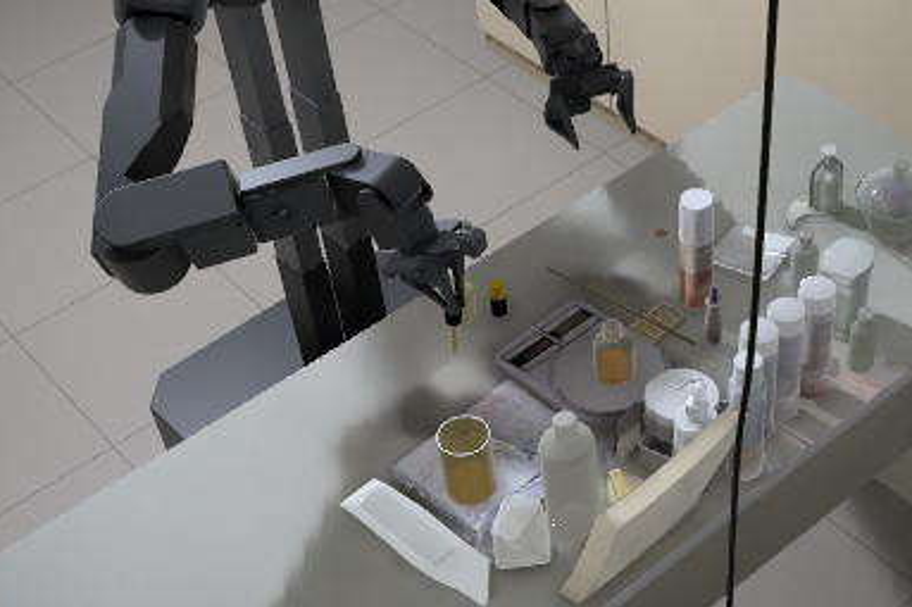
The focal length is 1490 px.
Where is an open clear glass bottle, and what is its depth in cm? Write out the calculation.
Location: (613, 355)
Opposite edges: (614, 318), (614, 385)
Span in the image = 385 − 318 = 67 px
True span ≈ 8.9 cm
Distance = focal length × true span / span in the image = 1490 × 8.9 / 67 = 197.9 cm
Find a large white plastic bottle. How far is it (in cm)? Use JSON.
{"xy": [567, 501], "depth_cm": 180.3}
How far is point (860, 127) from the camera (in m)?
2.393
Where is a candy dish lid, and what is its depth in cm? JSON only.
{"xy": [877, 191], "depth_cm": 214.3}
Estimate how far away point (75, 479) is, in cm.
299.4
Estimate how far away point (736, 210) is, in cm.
227.6
